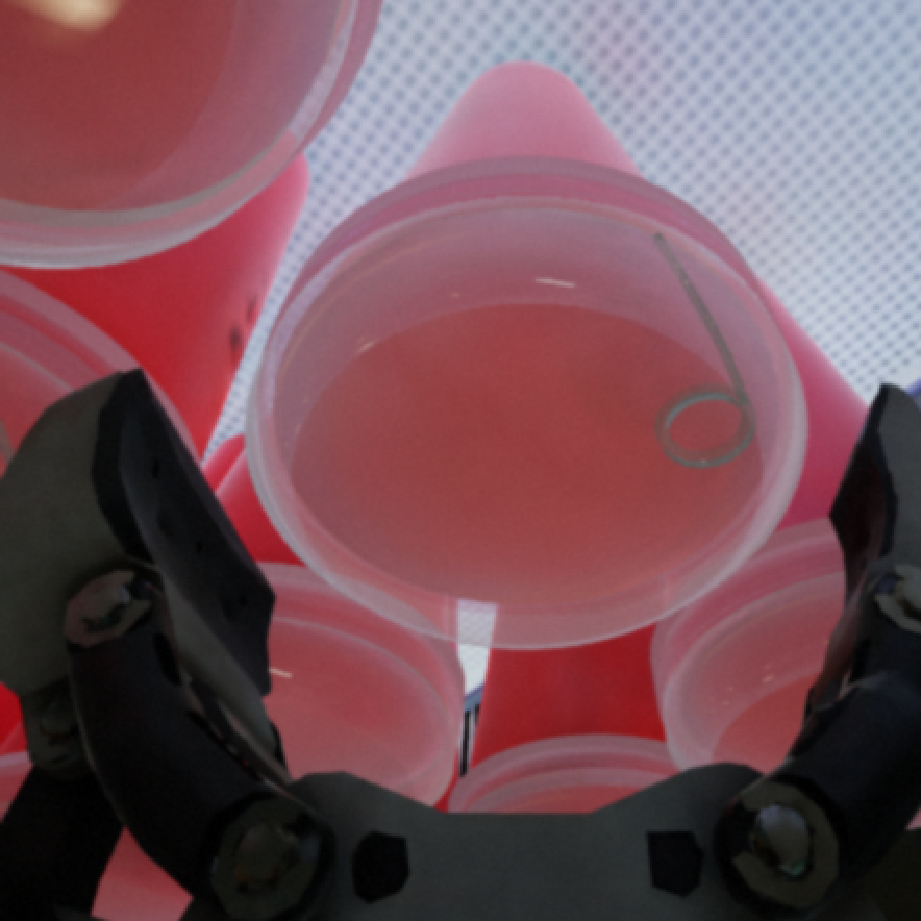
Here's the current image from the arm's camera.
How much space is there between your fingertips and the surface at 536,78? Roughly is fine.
12 centimetres
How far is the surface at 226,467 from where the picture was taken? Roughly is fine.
33 centimetres
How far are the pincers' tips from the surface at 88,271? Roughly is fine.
9 centimetres
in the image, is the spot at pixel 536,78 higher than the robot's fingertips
yes
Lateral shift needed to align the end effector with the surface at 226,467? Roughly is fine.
left: 14 centimetres
